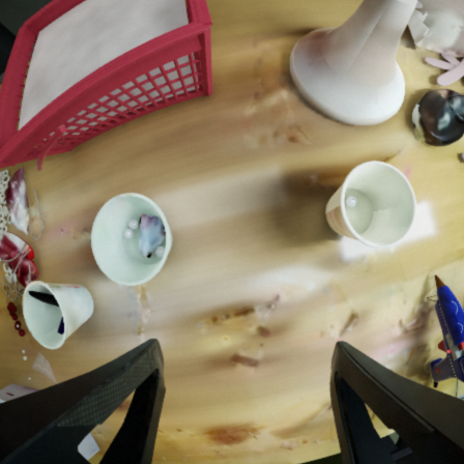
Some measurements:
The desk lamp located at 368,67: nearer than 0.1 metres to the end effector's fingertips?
no
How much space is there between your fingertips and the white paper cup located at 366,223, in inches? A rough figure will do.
8 inches
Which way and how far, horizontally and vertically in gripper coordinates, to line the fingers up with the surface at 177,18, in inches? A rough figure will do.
left: 3 inches, up: 8 inches
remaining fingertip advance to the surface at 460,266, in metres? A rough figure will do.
0.17 metres
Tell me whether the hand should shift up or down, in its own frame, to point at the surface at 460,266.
down
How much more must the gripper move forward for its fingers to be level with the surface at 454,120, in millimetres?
204 millimetres
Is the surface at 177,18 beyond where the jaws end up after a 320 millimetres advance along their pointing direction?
no
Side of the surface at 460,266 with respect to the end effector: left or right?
right
